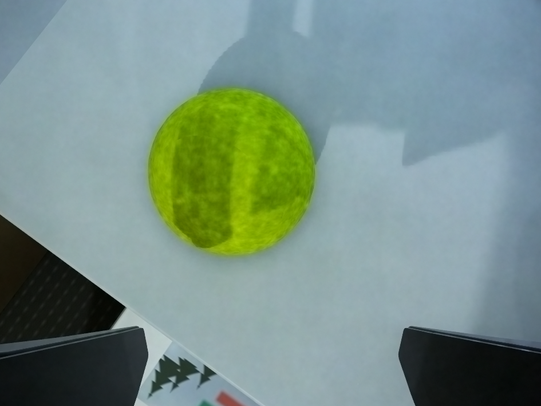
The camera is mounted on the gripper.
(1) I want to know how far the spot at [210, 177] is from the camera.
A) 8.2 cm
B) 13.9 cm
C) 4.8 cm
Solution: B) 13.9 cm
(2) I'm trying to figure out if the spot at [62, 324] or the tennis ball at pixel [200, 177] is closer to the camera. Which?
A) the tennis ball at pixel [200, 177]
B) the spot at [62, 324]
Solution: A) the tennis ball at pixel [200, 177]
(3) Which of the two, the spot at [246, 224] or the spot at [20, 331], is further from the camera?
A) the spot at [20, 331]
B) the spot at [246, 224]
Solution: A) the spot at [20, 331]
